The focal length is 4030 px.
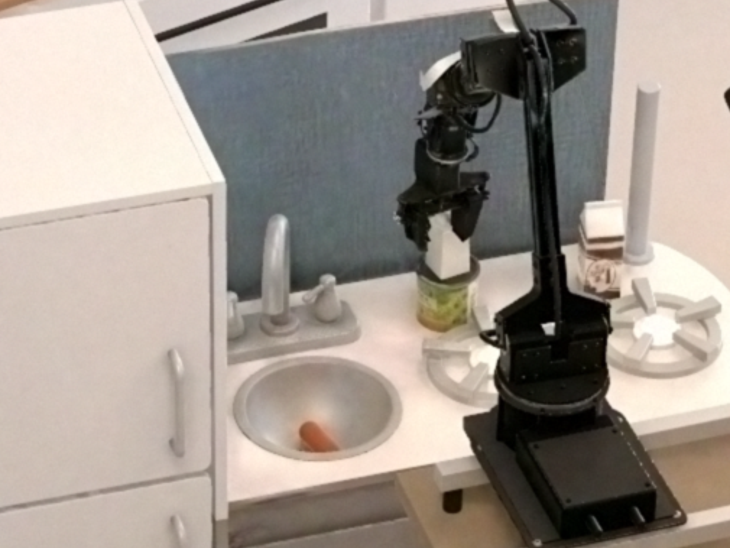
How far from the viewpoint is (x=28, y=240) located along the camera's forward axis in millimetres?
3515

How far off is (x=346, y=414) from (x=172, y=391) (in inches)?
12.86

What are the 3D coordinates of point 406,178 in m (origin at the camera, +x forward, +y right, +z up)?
(3.999, 0.042, 0.094)

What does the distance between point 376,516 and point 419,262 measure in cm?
28.1

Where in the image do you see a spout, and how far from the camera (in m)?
[271, 305], 3.840 m

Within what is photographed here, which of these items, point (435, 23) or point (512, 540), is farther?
point (435, 23)

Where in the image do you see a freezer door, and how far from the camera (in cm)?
(123, 310), 359.0 cm

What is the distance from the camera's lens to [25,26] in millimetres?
3736

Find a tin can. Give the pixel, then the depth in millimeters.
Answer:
[441,300], 3963 millimeters

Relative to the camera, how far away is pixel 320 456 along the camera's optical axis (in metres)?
3.82

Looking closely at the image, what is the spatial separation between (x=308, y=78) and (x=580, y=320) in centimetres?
47.0

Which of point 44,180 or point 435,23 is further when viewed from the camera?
point 435,23

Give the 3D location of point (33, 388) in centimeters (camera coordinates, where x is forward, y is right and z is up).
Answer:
(361.1, -29.5, -10.2)

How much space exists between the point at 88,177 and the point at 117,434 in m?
0.26

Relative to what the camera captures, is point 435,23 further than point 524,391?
Yes

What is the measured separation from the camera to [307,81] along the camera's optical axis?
12.775 feet

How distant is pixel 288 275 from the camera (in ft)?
12.89

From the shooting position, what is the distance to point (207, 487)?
374.0 cm

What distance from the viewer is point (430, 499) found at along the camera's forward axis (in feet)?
11.94

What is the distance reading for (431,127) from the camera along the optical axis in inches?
149.29

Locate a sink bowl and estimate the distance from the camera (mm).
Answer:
(272, 425), 3929 mm
